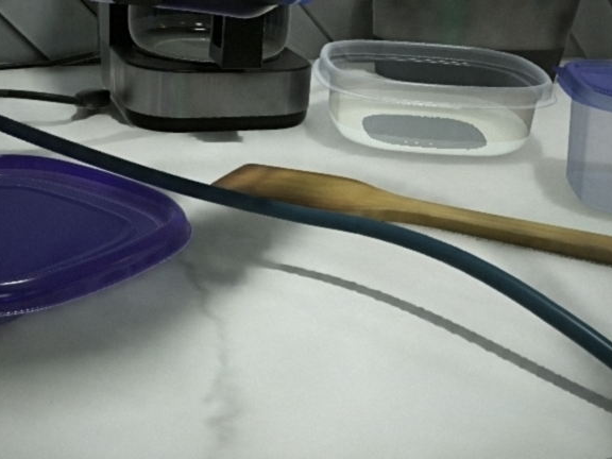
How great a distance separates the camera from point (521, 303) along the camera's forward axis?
0.359 m

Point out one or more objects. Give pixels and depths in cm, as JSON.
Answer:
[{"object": "clear food storage container", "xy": [362, 97], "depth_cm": 60.1}, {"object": "blue lid", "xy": [609, 81], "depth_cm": 57.2}, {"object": "wooden spatula", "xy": [417, 211], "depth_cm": 49.8}]

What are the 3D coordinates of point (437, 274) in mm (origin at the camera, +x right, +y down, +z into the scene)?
(63, 22, 441)

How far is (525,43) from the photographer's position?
84.1 cm

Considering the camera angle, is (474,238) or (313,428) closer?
(313,428)

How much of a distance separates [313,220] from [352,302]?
4.2 cm

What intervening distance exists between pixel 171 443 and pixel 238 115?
38.4 centimetres

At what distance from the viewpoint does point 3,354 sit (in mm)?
338

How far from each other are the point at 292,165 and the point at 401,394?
0.276 meters

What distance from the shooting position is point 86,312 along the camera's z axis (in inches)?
14.73

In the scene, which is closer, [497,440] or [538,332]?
[497,440]

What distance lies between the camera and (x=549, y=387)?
0.349 metres

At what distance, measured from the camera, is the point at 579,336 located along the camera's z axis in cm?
34.1

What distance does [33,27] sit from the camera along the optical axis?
792 millimetres

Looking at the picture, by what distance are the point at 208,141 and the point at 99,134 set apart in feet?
0.249

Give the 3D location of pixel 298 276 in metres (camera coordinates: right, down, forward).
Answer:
(-0.004, 0.022, 0.425)

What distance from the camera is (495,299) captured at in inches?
16.54

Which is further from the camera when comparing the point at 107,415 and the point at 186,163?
the point at 186,163
